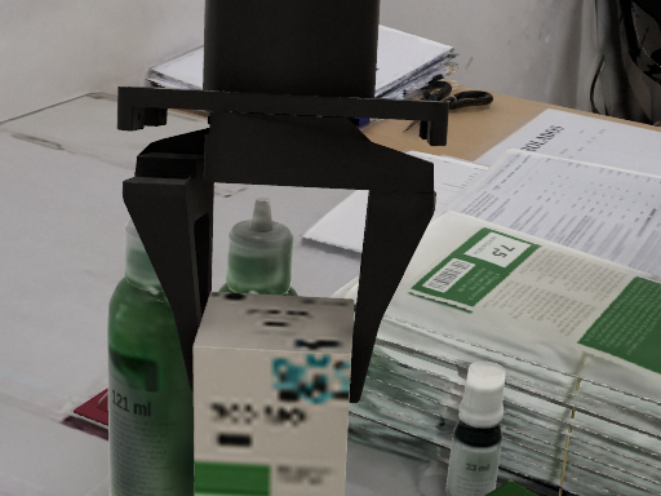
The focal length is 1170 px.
(1) I wonder if the surface at (506, 492) is further away from the camera than the black scissors @ (455, 103).
Solution: No
(2) What distance is there between the small dropper bottle @ (482, 454) and the surface at (484, 248)?
Solution: Approx. 5.7 inches
(3) Check whether the distance from the camera to the surface at (386, 402) is below 40 inches.
Solution: Yes
